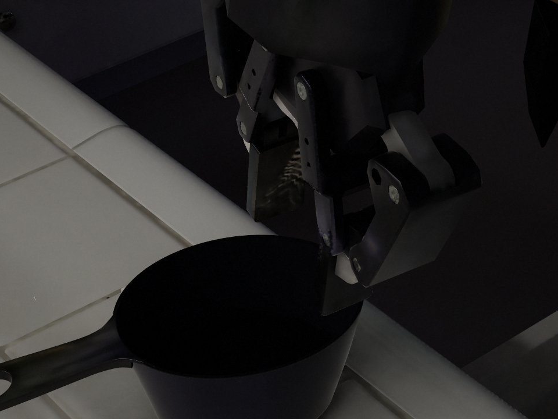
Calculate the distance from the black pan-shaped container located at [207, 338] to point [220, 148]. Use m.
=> 1.870
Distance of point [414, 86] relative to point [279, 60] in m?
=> 0.055
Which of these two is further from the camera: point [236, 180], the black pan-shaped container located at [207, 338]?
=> point [236, 180]
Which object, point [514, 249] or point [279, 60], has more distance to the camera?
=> point [514, 249]
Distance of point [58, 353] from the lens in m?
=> 0.607
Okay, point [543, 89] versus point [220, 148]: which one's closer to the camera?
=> point [543, 89]
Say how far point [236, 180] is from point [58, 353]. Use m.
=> 1.841
